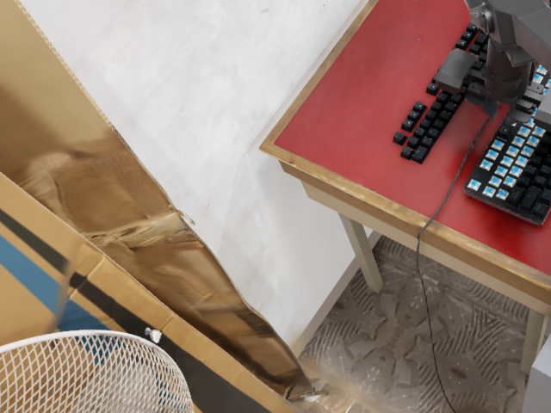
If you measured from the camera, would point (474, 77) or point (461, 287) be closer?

point (474, 77)

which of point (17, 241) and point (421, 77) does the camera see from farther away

point (421, 77)

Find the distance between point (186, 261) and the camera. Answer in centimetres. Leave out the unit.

106.4

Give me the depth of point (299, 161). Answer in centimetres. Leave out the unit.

119.1

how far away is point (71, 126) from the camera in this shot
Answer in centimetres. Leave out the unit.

76.3

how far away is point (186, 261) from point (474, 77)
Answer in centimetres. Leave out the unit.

48.8

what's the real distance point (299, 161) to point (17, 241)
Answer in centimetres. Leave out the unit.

59.0

